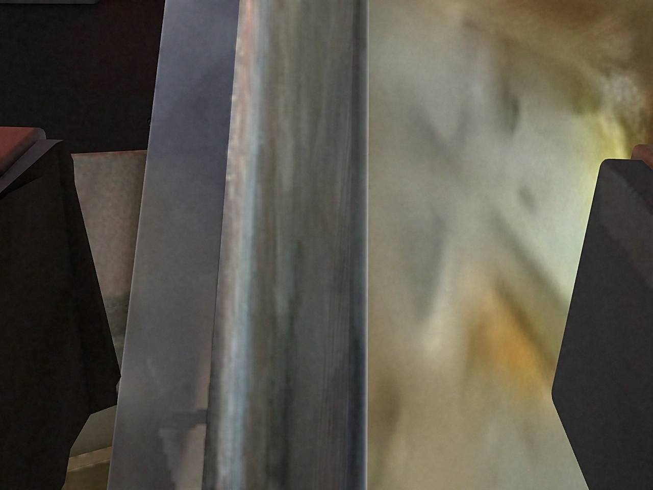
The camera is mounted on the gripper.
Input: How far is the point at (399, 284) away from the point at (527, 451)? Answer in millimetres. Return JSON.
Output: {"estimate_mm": 74}
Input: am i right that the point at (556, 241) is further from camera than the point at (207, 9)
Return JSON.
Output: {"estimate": true}
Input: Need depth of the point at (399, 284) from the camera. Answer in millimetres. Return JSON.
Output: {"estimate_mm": 244}
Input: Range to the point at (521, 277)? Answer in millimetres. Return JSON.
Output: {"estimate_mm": 273}
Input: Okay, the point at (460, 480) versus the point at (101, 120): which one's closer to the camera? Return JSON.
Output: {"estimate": "point at (460, 480)"}
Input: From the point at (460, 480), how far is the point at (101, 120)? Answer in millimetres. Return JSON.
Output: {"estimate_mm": 566}
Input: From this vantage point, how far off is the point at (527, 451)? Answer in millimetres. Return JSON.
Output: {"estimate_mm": 250}
